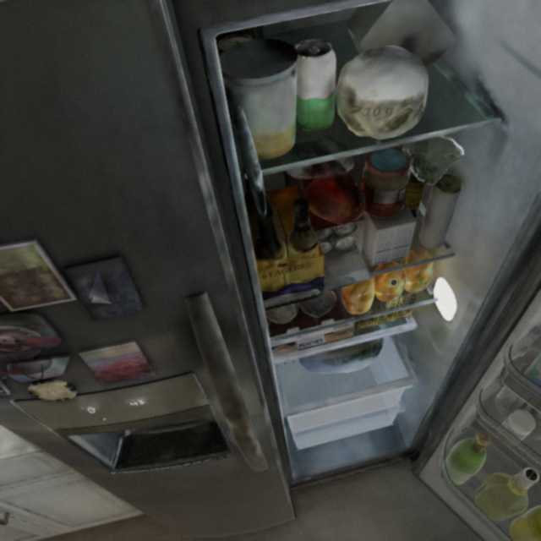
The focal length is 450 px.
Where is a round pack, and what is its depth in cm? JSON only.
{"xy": [375, 84], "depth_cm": 60.4}
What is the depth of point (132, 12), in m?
0.266
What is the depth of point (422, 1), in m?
0.675
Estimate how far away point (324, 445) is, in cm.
165.9
